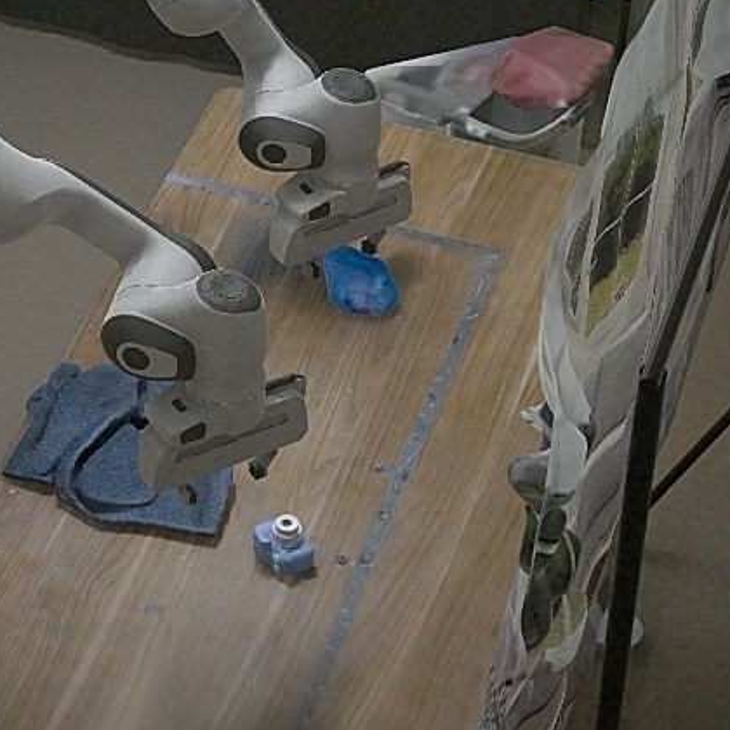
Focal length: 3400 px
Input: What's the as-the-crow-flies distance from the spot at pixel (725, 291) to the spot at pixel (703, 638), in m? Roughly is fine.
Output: 0.8 metres.
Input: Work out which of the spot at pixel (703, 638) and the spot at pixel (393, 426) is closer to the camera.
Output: The spot at pixel (393, 426).
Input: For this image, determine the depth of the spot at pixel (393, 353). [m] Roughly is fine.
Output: 4.3 metres.
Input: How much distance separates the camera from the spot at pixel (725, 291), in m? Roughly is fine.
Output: 5.8 metres.
